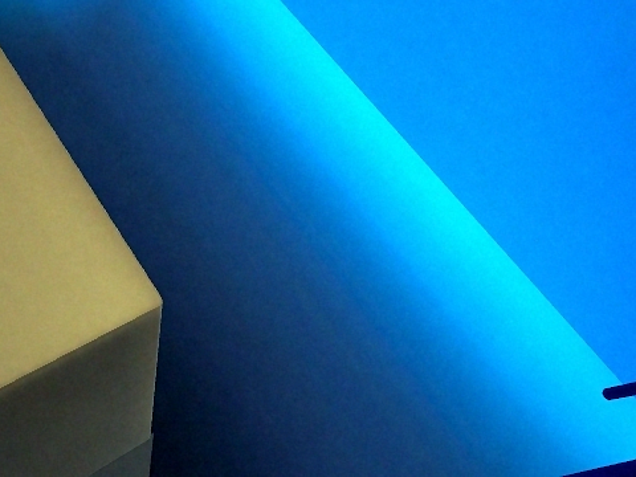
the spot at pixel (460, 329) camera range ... 118 cm.
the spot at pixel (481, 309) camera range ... 121 cm.
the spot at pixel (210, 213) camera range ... 118 cm.
